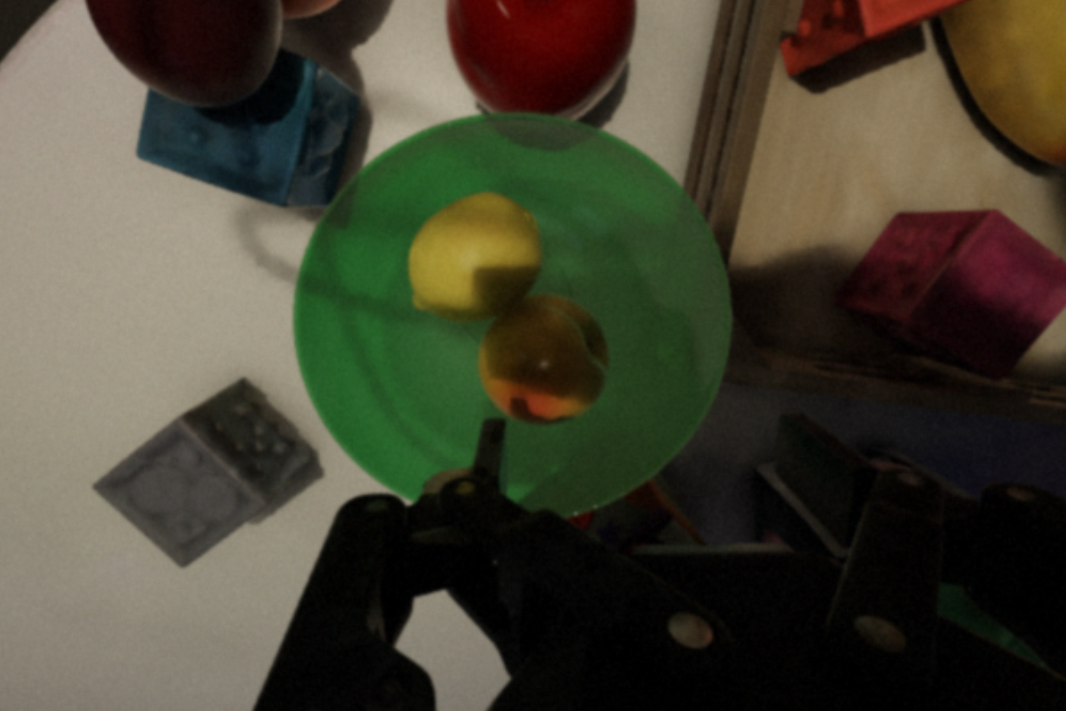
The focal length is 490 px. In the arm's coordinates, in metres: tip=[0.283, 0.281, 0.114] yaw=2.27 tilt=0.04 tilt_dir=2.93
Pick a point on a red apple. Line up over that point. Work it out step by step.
Red apple: at (504, 2)
Going straight down, the gripper lands at: (606, 379)
Offset right in the picture ≈ -0.041 m
Offset up in the picture ≈ 0.138 m
Picture right, in the arm's axes = (cos(yaw), sin(yaw)) = (cos(2.27), sin(2.27)) = (-0.644, 0.765)
Picture up, in the arm's axes = (-sin(yaw), cos(yaw)) = (-0.765, -0.644)
Move = offset right · picture right + offset up · picture up = -0.041 · (-0.644, 0.765) + 0.138 · (-0.765, -0.644) = (-0.079, -0.120) m
Goal = tip + move = (0.283, 0.281) + (-0.079, -0.120) = (0.204, 0.161) m
Distance to move = √((-0.079)² + (-0.120)²) = 0.144 m
Lined up before moving (within 0.02 m)? 0.144 ≥ 0.02, so no
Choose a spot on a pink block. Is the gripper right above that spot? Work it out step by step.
Pink block: at (947, 272)
Going straight down, the gripper lands at: (606, 379)
Offset right in the picture ≈ 0.137 m
Offset up in the picture ≈ 0.045 m
Picture right, in the arm's axes = (cos(yaw), sin(yaw)) = (cos(2.27), sin(2.27)) = (-0.644, 0.765)
Picture up, in the arm's axes = (-sin(yaw), cos(yaw)) = (-0.765, -0.644)
Move = offset right · picture right + offset up · picture up = 0.137 · (-0.644, 0.765) + 0.045 · (-0.765, -0.644) = (-0.123, 0.076) m
Goal = tip + move = (0.283, 0.281) + (-0.123, 0.076) = (0.160, 0.357) m
Distance to move = √((-0.123)² + 0.076²) = 0.145 m
Lined up (within 0.02 m)? 0.145 ≥ 0.02, so no
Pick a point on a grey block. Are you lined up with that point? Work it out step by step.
Grey block: at (229, 434)
Going straight down, the gripper lands at: (606, 379)
Offset right in the picture ≈ -0.174 m
Offset up in the picture ≈ -0.026 m
Picture right, in the arm's axes = (cos(yaw), sin(yaw)) = (cos(2.27), sin(2.27)) = (-0.644, 0.765)
Picture up, in the arm's axes = (-sin(yaw), cos(yaw)) = (-0.765, -0.644)
Move = offset right · picture right + offset up · picture up = -0.174 · (-0.644, 0.765) + (-0.026) · (-0.765, -0.644) = (0.132, -0.116) m
Goal = tip + move = (0.283, 0.281) + (0.132, -0.116) = (0.415, 0.165) m
Distance to move = √(0.132² + (-0.116)²) = 0.176 m
Lined up (within 0.02 m)? 0.176 ≥ 0.02, so no
